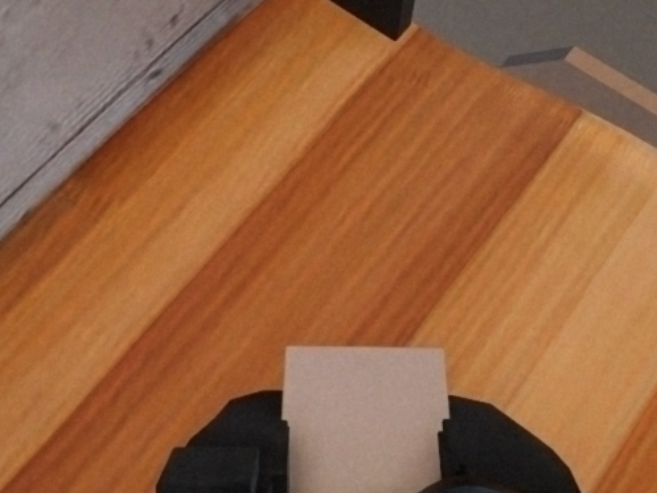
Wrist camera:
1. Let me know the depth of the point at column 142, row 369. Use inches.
Maybe 10.1 in.
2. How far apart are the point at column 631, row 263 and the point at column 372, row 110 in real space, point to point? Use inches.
roughly 3.5 in
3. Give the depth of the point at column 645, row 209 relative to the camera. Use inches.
It's 11.1 in away.
